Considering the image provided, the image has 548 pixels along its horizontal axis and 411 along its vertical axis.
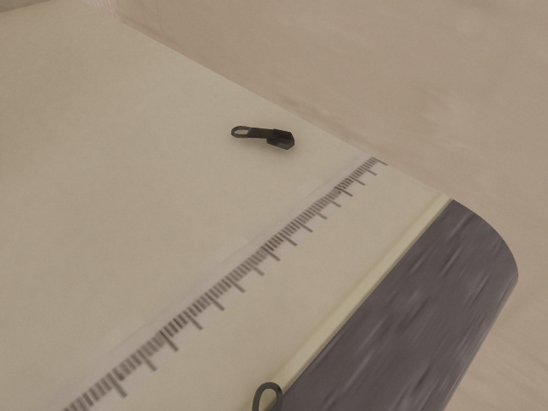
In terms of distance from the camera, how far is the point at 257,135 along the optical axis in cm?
19.8

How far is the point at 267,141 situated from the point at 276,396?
12.5 centimetres

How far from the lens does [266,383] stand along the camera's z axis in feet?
0.380

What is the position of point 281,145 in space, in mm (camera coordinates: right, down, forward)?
(4, -31, 196)

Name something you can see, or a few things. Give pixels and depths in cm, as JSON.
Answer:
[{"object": "dark grey zipper slider", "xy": [253, 408], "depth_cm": 11.0}]

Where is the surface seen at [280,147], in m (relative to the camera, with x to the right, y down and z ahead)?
(0.003, -0.030, 0.197)

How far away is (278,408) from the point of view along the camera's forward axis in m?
0.112

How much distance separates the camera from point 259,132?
20.0 cm

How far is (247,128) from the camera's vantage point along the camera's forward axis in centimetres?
20.5

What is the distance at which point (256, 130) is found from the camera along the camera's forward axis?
0.662 feet

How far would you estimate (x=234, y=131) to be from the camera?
205 mm

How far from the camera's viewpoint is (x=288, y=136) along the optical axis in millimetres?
195
